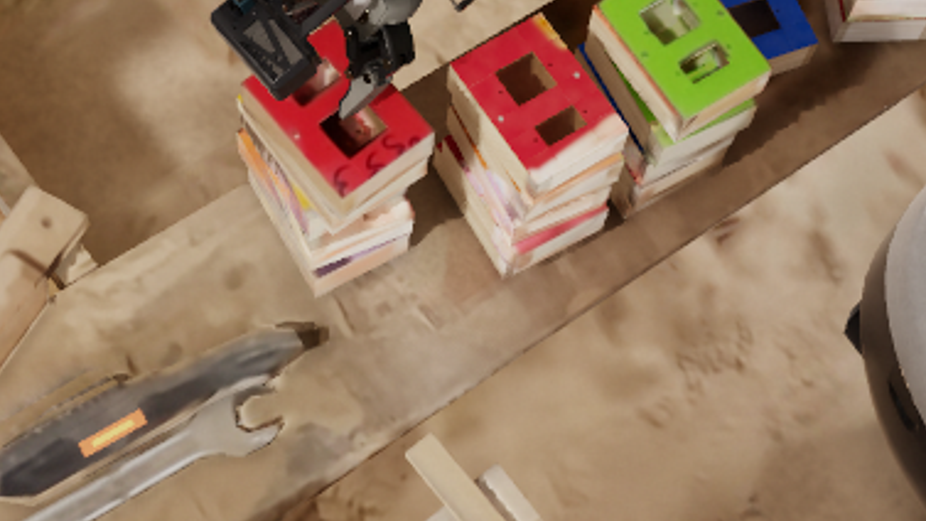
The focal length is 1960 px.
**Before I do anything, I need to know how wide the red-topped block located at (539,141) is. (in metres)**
Width-wise, the red-topped block located at (539,141) comes in at 0.09 meters.

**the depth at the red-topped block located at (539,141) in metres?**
The range from the camera to the red-topped block located at (539,141) is 1.38 meters.

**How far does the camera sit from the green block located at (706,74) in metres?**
The estimated depth of the green block located at (706,74) from the camera is 1.45 meters.

